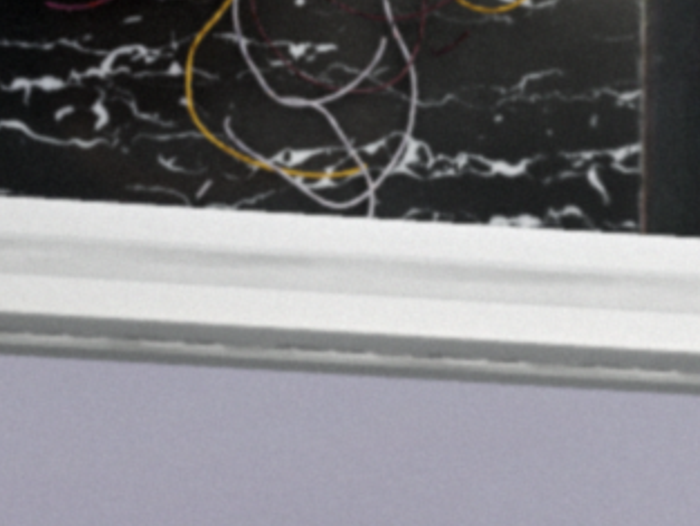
Question: How distant is the spot at pixel (334, 155) from the spot at pixel (390, 336)?
1: 52.2 centimetres 2: 106.2 centimetres
Answer: 2

Question: Can you tell how far the spot at pixel (370, 305) is from the camera?
1: 163.6 centimetres 2: 75.3 centimetres
Answer: 2

Question: What distance separates the spot at pixel (50, 151) from the camera?
1: 98.3 centimetres 2: 180.8 centimetres
Answer: 2

Question: I want to know how far the spot at pixel (390, 336) is from the camera.
1: 53.7 centimetres 2: 147.7 centimetres 3: 75.2 centimetres 4: 105.4 centimetres
Answer: 3

Question: How far does the camera sit from the spot at pixel (334, 30)?
1: 184.1 centimetres 2: 121.9 centimetres
Answer: 1

Question: what depth is the spot at pixel (334, 155) at
1: 181.1 centimetres 2: 118.7 centimetres
Answer: 1

Question: is the spot at pixel (12, 316) closer than 170 centimetres to the camera
1: No 2: Yes
Answer: 2

Question: Let me know the depth of the spot at pixel (629, 263).
1: 48.1 centimetres 2: 30.4 centimetres 3: 75.9 centimetres
Answer: 3

